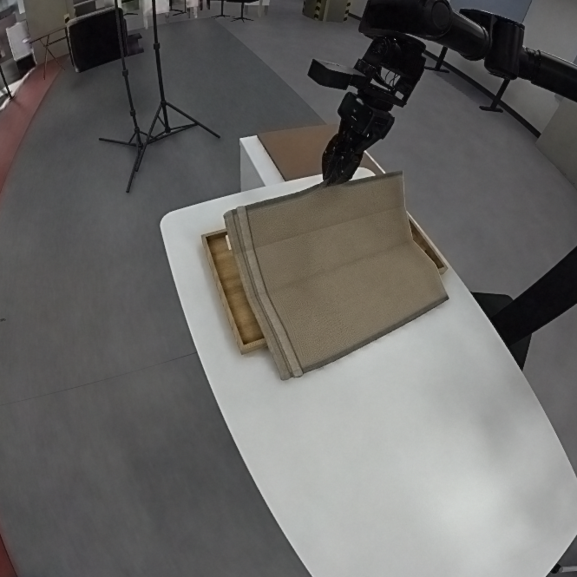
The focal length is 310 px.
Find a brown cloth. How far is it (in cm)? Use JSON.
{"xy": [324, 247], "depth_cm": 60.5}
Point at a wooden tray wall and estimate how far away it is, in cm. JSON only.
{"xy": [237, 338], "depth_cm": 49.5}
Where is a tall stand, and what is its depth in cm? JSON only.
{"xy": [162, 96], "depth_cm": 169.9}
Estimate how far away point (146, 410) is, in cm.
106.3
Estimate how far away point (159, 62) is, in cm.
148.3
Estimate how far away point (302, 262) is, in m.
0.59
